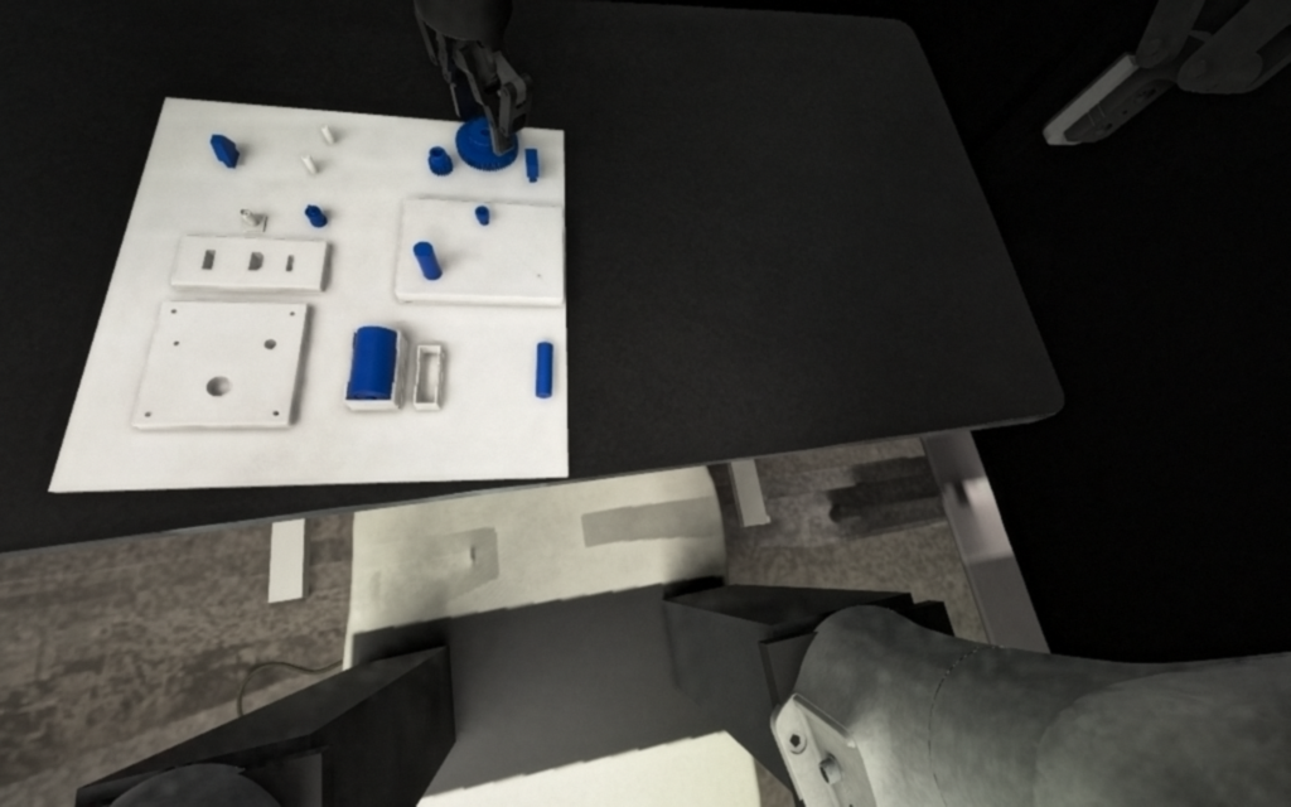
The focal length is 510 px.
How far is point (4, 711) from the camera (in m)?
0.956
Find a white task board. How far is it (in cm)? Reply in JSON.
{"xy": [202, 320], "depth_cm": 43.2}
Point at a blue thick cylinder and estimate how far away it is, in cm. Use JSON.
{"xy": [378, 381], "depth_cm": 41.8}
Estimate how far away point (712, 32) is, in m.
0.663
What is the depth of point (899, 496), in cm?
138.4
